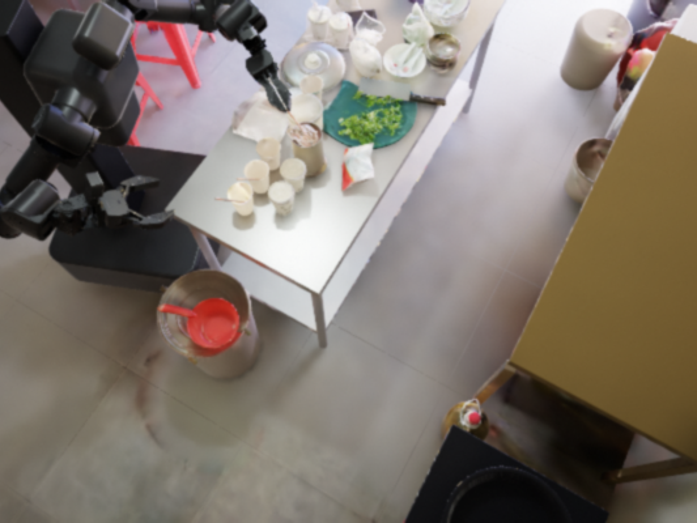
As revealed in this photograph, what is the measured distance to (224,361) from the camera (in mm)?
2217

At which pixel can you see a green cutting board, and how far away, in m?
(340, 111), 2.088 m

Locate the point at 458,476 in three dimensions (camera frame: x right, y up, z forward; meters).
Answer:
(0.330, -0.647, 1.809)

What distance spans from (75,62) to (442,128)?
66.21 inches

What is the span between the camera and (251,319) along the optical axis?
87.68 inches

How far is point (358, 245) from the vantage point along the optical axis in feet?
8.356

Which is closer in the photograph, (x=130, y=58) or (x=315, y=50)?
(x=130, y=58)

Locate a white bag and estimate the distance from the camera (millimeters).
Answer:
[263,123], 2063 millimeters

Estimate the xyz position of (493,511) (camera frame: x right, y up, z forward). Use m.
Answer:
(0.420, -0.725, 1.743)

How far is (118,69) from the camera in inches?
65.12

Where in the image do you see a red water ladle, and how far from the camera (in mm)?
(216, 319), 2151 mm

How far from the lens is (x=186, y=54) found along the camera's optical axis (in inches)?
114.86

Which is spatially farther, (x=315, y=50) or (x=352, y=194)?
(x=315, y=50)

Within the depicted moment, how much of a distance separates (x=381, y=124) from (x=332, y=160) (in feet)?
0.686

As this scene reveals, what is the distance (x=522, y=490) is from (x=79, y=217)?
4.717 feet

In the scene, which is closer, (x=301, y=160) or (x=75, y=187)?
(x=301, y=160)

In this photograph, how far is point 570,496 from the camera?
5.867ft

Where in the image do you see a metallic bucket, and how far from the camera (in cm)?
(236, 364), 232.7 cm

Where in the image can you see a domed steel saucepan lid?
(334, 72)

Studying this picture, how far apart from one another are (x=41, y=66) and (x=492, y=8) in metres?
1.606

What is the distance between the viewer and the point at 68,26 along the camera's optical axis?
63.46 inches

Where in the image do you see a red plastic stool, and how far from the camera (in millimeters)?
[174, 37], 2818 millimeters

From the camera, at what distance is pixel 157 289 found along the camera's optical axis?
249.8 cm
